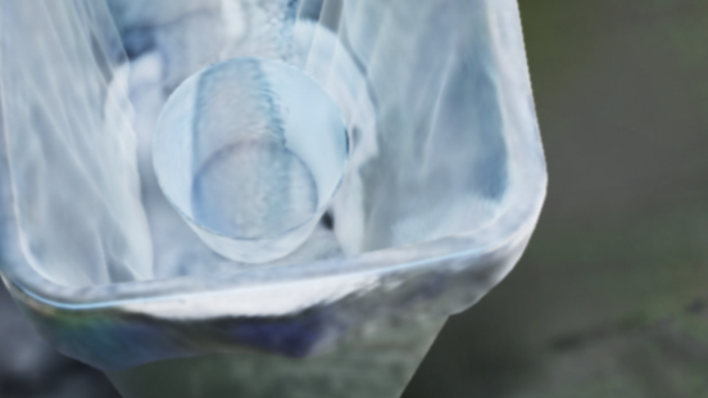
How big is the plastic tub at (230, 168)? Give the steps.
Actual size ~ 15.4 cm
Edges: (195, 232), (302, 70)
Apparent size = sqrt((302 - 195)**2 + (232 - 70)**2) = 194 px
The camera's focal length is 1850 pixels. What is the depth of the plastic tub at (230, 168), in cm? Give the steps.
Distance from the camera = focal length * actual size / apparent size = 1850 * 15.4 / 194 = 146.9 cm
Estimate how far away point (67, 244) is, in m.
1.09
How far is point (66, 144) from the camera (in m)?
1.15
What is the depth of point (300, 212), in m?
1.51
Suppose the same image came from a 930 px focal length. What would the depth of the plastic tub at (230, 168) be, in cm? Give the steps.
Distance from the camera = focal length * actual size / apparent size = 930 * 15.4 / 194 = 73.8 cm
